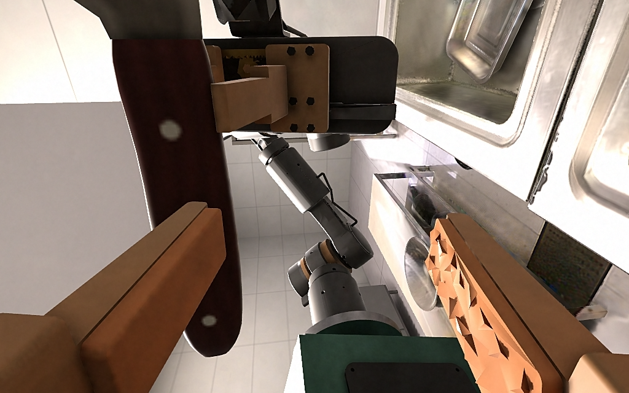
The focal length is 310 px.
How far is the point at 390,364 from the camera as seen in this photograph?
0.350 meters

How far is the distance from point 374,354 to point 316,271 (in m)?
0.223

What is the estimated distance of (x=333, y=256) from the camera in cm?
58.8

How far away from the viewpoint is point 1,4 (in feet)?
3.406

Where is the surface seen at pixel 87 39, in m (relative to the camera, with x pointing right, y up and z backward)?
(-0.825, 0.570, -1.114)

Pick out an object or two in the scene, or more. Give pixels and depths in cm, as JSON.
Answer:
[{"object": "steel tray", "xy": [480, 54], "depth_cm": 67.7}]

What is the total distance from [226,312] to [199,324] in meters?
0.011

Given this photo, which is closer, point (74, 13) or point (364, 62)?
point (364, 62)

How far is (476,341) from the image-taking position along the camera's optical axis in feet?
0.139

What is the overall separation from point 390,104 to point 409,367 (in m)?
0.323

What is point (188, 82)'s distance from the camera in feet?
0.266

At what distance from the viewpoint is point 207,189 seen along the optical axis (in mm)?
94

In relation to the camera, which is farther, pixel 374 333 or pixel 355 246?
pixel 355 246

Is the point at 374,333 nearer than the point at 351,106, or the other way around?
the point at 351,106

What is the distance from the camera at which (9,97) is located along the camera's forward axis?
116.3 centimetres

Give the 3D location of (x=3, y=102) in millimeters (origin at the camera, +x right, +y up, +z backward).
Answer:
(-1186, 357, -1168)

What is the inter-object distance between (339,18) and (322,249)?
99.0 centimetres

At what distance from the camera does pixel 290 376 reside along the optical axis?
383 millimetres
